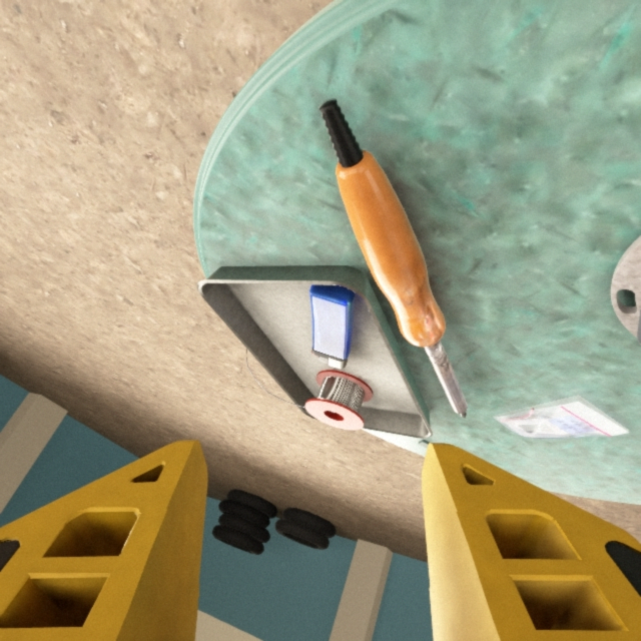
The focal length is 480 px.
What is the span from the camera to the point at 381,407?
38.8cm

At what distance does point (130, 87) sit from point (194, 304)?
2.271 ft

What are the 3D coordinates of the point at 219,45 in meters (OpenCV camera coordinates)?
(-0.146, -0.398, 0.699)

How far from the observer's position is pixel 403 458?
1.900 metres

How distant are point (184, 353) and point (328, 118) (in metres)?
1.687

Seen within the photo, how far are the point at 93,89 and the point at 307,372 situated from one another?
2.493 ft

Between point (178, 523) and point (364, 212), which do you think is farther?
point (364, 212)

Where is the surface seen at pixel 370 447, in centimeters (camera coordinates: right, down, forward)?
(19.8, 50.5, 192.6)

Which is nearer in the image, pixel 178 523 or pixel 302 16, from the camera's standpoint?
pixel 178 523

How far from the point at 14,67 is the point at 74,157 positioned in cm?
19.5

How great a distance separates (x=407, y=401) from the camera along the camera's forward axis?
1.188ft

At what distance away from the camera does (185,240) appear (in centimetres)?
115.2

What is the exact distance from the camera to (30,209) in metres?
1.284

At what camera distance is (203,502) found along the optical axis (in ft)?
0.332

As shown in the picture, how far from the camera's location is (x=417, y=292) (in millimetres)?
222

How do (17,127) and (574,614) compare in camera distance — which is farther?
(17,127)

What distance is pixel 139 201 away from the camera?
108.4cm
